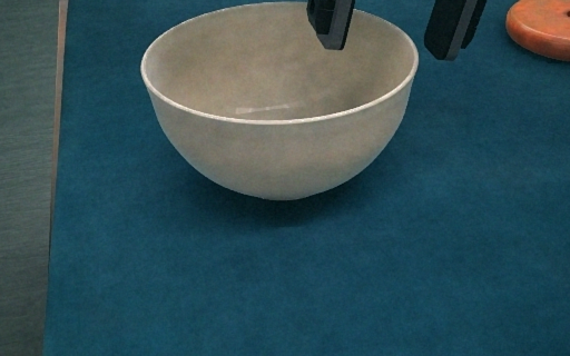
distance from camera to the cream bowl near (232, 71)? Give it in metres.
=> 0.361 meters
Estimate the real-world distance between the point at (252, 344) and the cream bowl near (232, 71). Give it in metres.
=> 0.156 meters
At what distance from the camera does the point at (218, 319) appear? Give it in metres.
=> 0.264 meters
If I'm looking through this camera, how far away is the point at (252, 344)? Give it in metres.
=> 0.254 meters
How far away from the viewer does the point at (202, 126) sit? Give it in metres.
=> 0.270 meters
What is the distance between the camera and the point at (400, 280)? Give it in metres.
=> 0.278 meters
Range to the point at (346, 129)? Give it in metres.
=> 0.270 meters
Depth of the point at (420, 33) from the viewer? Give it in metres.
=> 0.466 meters
